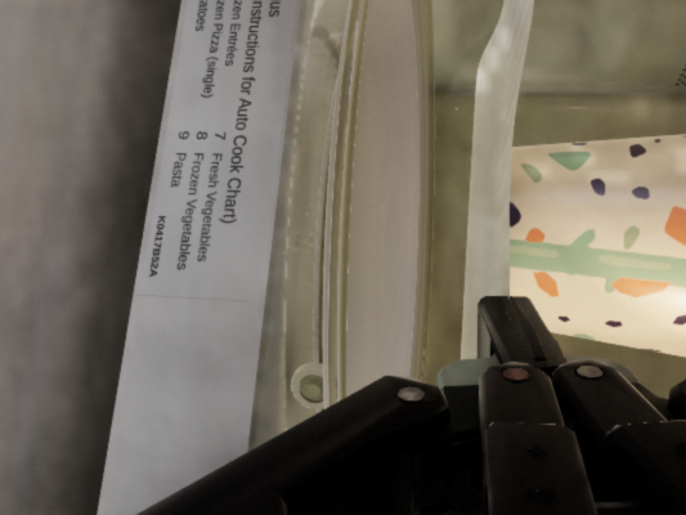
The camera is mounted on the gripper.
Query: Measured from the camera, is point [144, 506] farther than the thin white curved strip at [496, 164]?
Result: No
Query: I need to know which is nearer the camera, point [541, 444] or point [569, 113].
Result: It looks like point [541, 444] is nearer.
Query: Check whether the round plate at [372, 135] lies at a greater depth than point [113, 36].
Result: Yes
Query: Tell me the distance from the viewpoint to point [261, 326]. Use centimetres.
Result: Close to 15.4cm.
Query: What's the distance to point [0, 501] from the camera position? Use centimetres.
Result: Approximately 14.8cm.
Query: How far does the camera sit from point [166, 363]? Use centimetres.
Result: Its depth is about 15.6cm.
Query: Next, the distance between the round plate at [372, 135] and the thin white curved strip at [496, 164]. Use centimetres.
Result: Looks like 5.8cm.
